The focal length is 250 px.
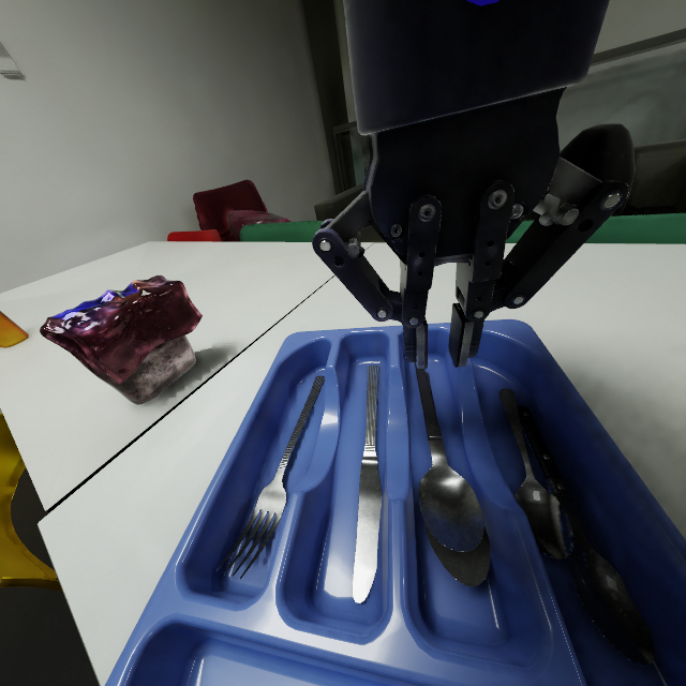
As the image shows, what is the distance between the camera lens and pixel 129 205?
1378 millimetres

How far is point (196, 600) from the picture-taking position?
0.137m

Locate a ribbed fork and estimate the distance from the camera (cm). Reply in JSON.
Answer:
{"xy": [276, 502], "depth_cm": 21.0}

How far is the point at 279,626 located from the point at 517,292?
0.207 m

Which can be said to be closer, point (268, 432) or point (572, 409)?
point (572, 409)

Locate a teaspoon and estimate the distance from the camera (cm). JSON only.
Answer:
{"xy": [552, 525], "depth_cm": 16.4}

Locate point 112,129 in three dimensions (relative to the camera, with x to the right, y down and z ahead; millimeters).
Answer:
(-1181, -1093, 1264)

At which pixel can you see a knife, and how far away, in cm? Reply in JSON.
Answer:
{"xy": [368, 475], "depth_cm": 21.1}

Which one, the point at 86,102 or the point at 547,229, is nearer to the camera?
the point at 547,229

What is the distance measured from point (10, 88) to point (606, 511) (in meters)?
2.072

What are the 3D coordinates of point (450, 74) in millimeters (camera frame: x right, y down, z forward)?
(28, -70, 65)

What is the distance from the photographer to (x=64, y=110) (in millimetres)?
1128

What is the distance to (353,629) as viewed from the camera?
0.407 feet

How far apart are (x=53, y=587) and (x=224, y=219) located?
1802 millimetres

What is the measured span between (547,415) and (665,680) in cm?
13.7

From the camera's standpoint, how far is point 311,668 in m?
0.138

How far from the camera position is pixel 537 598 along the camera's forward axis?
11.6cm

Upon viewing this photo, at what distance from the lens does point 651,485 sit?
6.99 inches

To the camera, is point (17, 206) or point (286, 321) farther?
point (17, 206)

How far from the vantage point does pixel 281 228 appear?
101.5cm
